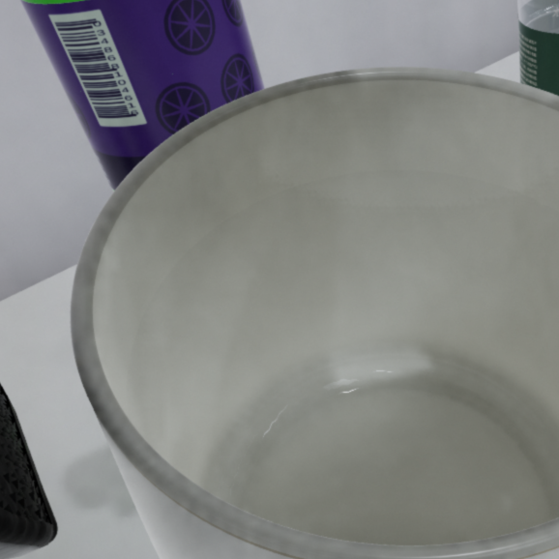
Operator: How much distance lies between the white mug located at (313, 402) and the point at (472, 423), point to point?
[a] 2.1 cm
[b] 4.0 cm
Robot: b
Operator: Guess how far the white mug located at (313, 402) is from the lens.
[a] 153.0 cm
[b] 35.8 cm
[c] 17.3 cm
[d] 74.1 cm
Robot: c
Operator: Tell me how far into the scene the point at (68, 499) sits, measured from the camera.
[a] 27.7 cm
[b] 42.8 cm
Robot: a
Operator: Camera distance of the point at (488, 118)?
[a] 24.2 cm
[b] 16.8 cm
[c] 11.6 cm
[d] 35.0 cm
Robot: c
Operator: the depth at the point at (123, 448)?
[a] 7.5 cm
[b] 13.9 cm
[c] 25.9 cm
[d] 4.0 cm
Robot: a
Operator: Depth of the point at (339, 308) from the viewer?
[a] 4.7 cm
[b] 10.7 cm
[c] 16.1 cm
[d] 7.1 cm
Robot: c
